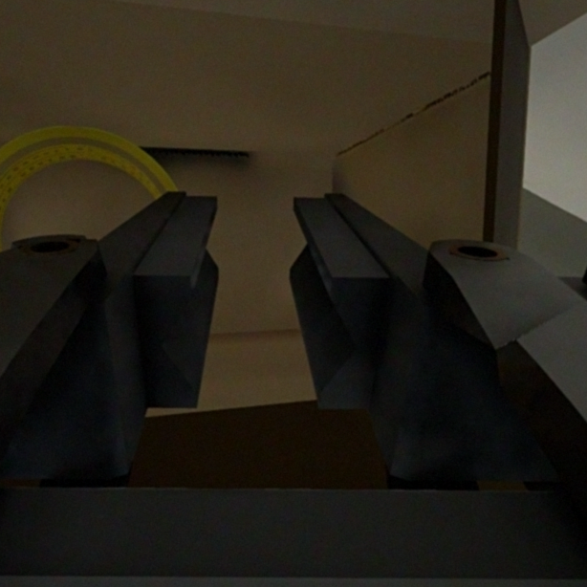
[request] Would the jaws have to travel up or down in the wrist-cam image to be aimed directly at the point at column 136, row 3?
[reply] up
[request] Report the depth value at the point at column 136, row 3. Give it in centimetres.
[reply] 10.4 cm
[request] State whether the point at column 136, row 3 appears left or right of the gripper.
[reply] left
